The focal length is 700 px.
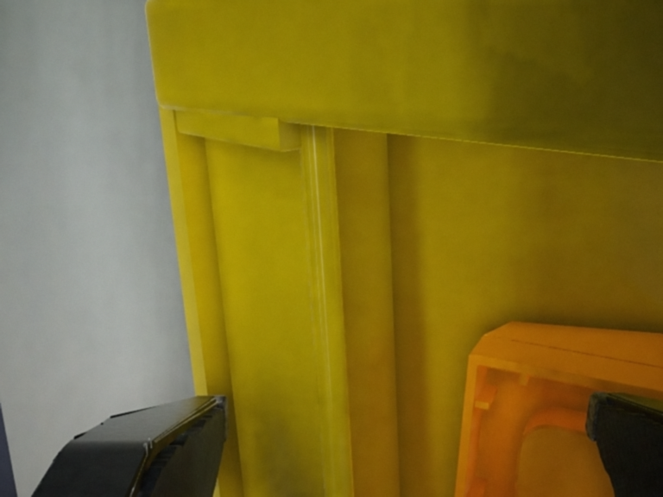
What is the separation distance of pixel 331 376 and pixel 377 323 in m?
0.042

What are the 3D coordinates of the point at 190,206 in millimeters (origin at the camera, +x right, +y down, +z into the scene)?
(-16, -5, 81)

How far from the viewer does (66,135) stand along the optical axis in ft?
0.365

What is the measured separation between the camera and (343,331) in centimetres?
6.6

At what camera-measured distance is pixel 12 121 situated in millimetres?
111

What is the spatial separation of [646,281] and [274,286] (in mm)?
61

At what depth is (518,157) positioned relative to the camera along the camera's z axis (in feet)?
0.330

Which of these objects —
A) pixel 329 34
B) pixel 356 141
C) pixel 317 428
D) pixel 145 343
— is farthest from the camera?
pixel 145 343

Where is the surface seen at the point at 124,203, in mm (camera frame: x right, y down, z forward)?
(-34, -7, 113)

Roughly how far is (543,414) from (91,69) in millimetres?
83

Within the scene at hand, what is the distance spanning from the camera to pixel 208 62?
0.218 feet

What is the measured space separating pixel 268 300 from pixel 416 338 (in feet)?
0.138

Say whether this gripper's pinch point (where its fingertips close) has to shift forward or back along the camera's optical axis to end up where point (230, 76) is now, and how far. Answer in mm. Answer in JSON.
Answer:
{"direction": "back", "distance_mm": 21}

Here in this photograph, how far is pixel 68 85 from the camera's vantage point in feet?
0.357

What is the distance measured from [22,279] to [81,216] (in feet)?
0.054

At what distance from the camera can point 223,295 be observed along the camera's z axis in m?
0.085

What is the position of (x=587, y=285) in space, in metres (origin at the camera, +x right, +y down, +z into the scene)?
(0.038, 0.006, 0.105)

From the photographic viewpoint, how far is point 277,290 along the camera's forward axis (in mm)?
73

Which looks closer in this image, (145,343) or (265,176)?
(265,176)

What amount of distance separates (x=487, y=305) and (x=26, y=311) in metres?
0.078

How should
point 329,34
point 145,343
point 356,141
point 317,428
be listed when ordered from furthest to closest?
point 145,343
point 356,141
point 317,428
point 329,34

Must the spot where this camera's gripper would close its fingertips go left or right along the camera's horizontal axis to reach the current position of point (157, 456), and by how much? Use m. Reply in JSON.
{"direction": "left", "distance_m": 0.023}

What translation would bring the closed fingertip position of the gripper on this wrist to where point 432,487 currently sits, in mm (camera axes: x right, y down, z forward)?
(7, 21, 34)

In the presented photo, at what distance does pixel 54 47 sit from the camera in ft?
0.352

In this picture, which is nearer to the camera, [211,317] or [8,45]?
[211,317]

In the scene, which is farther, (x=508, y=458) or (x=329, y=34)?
(x=508, y=458)

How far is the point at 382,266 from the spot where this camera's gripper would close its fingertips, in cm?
2.8
